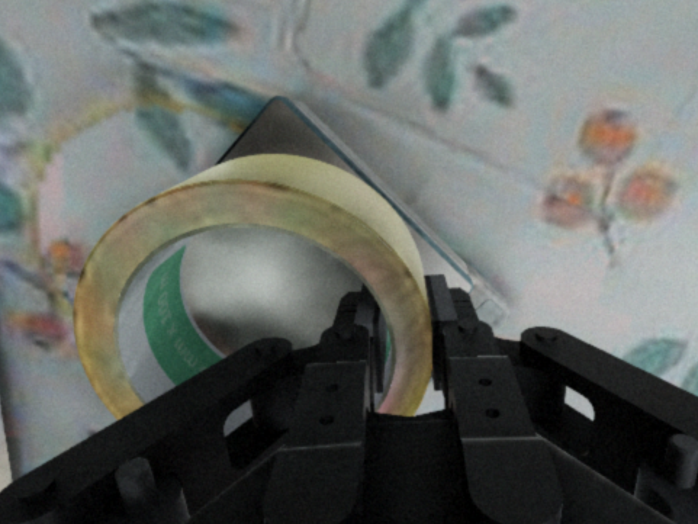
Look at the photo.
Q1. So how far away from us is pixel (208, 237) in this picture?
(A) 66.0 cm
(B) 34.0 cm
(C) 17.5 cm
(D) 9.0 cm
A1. (C) 17.5 cm

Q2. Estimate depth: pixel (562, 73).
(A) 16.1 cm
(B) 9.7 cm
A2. (A) 16.1 cm

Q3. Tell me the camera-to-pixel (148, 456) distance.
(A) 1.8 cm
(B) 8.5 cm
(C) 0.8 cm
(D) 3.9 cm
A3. (B) 8.5 cm

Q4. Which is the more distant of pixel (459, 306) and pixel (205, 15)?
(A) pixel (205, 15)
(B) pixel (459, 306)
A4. (A) pixel (205, 15)

